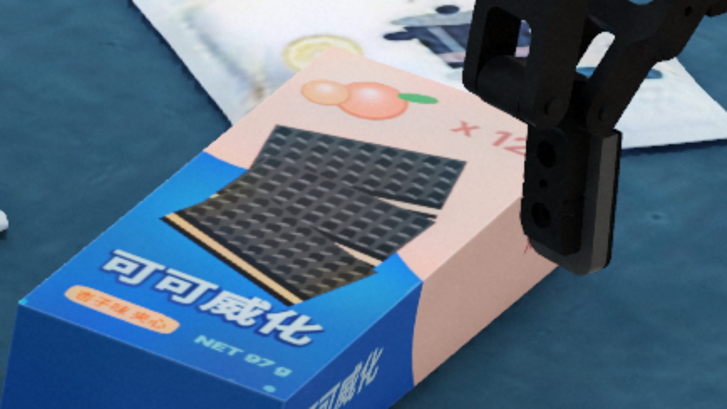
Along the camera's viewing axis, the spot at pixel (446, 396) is 2.17m out.
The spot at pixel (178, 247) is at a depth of 2.14m.
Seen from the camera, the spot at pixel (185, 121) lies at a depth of 2.33m.
